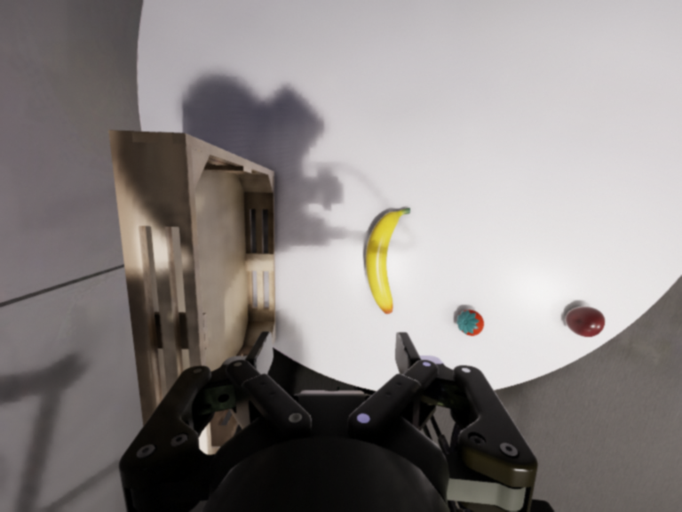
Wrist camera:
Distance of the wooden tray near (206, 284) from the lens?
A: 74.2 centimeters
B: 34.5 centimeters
B

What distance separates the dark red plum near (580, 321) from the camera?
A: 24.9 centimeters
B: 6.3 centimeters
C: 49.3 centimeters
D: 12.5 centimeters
C

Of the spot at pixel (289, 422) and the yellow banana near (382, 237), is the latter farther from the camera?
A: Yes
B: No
A

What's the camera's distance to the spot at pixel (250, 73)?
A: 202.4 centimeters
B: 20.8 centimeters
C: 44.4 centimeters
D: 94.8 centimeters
C

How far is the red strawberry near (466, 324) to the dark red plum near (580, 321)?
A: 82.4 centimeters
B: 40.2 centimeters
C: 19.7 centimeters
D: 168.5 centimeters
C

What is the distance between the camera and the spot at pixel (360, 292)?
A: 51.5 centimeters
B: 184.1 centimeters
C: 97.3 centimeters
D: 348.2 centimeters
A

